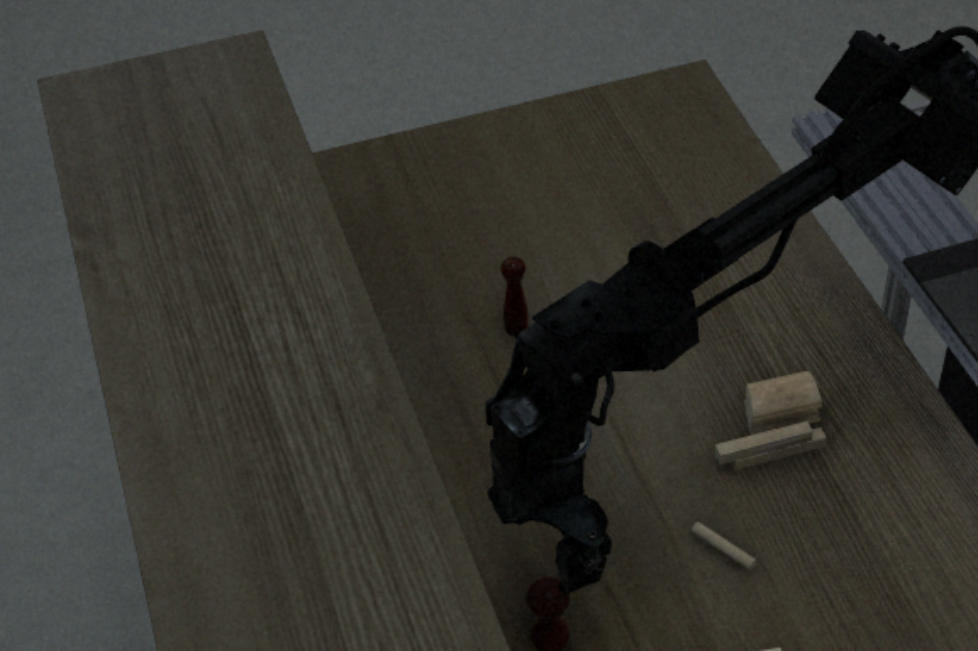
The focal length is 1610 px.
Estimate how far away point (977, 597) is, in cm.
104.2
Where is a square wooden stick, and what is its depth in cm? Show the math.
Location: (770, 441)
Edges: (715, 455), (811, 430)
Span in pixels = √((811 − 715)² + (455 − 430)²) = 99 px
Actual span ≈ 7.1 cm
Distance = focal length × actual span ÷ span in pixels = 1610 × 7.1 ÷ 99 = 115.5 cm
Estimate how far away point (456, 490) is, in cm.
111.7
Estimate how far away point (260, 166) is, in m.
1.162
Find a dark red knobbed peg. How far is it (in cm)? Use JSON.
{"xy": [555, 628], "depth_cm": 100.6}
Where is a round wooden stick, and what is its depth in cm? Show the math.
Location: (702, 534)
Edges: (693, 525), (754, 566)
Span in pixels = √((754 − 693)² + (566 − 525)²) = 73 px
Actual span ≈ 5.0 cm
Distance = focal length × actual span ÷ span in pixels = 1610 × 5.0 ÷ 73 = 110.3 cm
